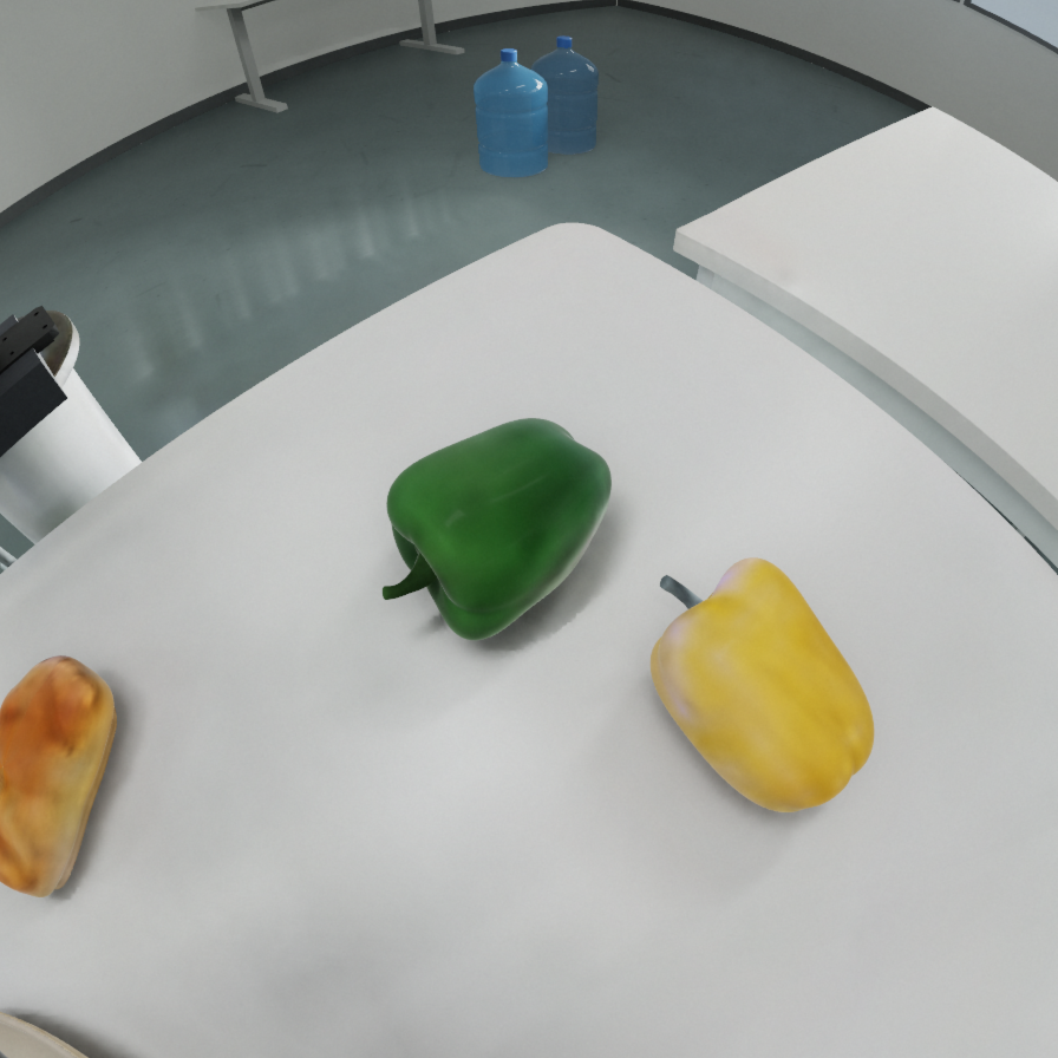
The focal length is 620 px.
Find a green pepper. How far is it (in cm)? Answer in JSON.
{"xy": [508, 536], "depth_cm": 21.2}
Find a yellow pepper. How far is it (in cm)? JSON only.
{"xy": [814, 709], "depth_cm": 17.1}
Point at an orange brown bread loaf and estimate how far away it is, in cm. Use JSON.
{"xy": [17, 821], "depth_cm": 19.4}
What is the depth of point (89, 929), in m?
0.206
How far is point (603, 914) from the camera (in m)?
0.200
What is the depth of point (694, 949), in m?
0.188
